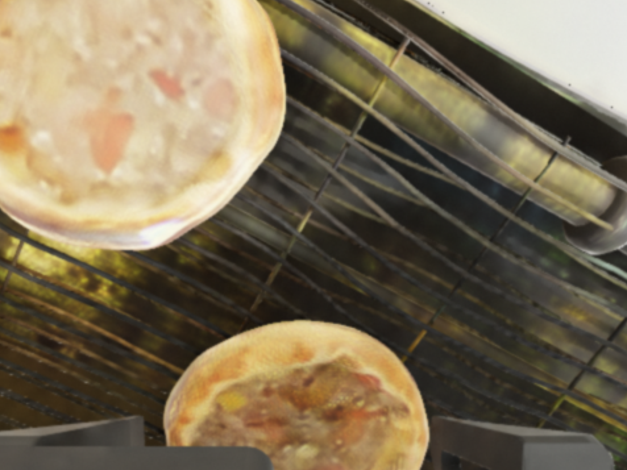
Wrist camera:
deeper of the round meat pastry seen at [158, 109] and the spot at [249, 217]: spot at [249, 217]
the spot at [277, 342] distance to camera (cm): 20.9
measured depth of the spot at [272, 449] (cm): 23.0
